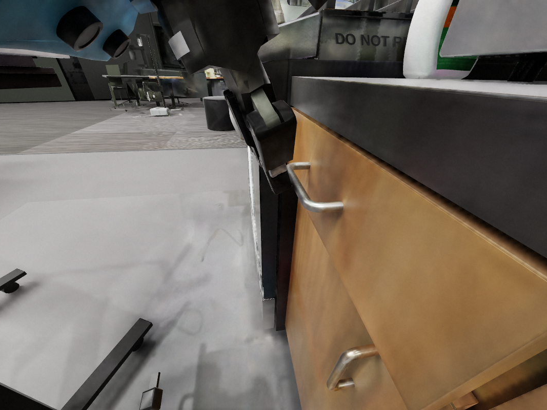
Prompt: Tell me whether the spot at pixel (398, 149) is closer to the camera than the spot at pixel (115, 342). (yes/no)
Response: yes

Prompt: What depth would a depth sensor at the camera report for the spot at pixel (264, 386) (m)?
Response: Measured from the camera, the spot at pixel (264, 386) is 0.654 m away.

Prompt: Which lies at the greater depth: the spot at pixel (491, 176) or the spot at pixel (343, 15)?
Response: Between the spot at pixel (491, 176) and the spot at pixel (343, 15), the one lying at greater depth is the spot at pixel (343, 15).

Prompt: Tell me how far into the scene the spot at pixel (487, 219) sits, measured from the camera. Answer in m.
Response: From where the picture was taken, the spot at pixel (487, 219) is about 0.073 m away.

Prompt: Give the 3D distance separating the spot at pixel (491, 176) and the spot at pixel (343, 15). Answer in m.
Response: The estimated distance from the spot at pixel (343, 15) to the spot at pixel (491, 176) is 0.344 m.

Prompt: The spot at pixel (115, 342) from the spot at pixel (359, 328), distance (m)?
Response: The straight-line distance between the spot at pixel (115, 342) and the spot at pixel (359, 328) is 0.941 m.

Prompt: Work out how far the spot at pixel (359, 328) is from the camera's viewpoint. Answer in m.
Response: The photo places the spot at pixel (359, 328) at a depth of 0.223 m.

